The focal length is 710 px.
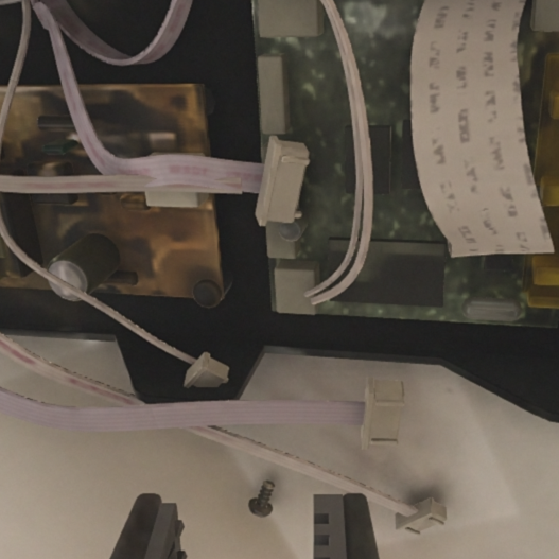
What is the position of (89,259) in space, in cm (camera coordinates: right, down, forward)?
(-3.6, -0.4, 13.6)

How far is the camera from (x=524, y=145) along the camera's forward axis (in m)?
0.095

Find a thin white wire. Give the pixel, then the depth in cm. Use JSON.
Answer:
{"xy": [204, 371], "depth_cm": 13.5}

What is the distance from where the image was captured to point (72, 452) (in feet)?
0.615

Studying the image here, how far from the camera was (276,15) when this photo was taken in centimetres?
11.7

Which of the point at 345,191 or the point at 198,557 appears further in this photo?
the point at 198,557

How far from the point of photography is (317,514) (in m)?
0.093

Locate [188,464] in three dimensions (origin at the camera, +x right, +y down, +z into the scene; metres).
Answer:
(-0.023, 0.047, 0.180)

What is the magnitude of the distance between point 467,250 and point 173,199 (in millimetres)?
54

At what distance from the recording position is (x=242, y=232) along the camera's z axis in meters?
0.146

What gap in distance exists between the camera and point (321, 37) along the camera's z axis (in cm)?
12.2

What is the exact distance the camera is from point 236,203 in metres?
0.144

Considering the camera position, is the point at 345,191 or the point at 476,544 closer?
the point at 345,191

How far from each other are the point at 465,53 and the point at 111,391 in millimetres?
89

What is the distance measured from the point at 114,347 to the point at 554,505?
10.9 centimetres

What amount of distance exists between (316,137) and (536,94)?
0.124 ft

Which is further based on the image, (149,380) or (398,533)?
(398,533)

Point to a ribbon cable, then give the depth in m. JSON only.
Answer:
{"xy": [287, 171], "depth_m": 0.115}

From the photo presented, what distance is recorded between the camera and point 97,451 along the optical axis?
0.608 feet
